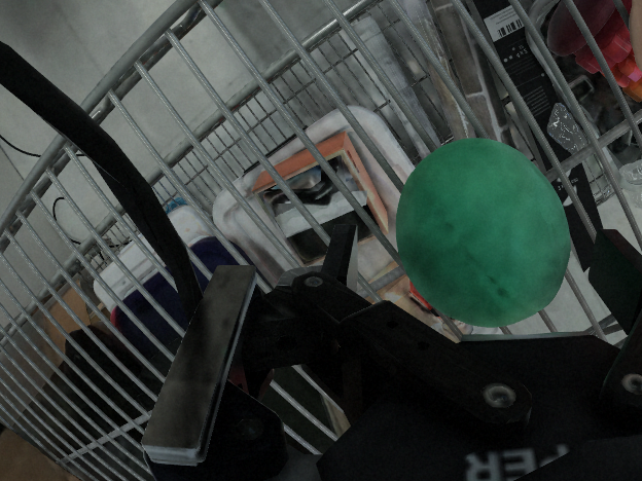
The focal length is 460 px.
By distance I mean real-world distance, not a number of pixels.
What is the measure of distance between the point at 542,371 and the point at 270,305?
66mm

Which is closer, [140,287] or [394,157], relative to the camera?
[140,287]

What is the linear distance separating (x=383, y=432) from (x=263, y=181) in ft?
1.73

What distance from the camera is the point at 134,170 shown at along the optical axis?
7.6 centimetres

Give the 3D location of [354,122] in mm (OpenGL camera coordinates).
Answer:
(13, 46, -176)

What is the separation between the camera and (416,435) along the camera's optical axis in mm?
70

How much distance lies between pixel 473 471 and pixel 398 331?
1.25 inches

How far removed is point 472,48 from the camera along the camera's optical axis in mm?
618

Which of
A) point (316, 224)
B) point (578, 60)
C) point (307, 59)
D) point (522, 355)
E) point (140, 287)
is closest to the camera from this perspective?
point (522, 355)

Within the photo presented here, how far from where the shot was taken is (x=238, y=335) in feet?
0.30

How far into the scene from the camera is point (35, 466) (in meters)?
0.31

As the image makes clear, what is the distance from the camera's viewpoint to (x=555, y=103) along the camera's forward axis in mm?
572

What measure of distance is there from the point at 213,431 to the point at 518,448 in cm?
4.9

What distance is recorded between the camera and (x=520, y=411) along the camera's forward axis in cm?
6.4

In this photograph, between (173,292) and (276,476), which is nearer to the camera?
(276,476)

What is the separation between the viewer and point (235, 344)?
0.294 ft

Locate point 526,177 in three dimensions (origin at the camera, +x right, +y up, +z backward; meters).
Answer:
(0.066, 0.020, -0.137)
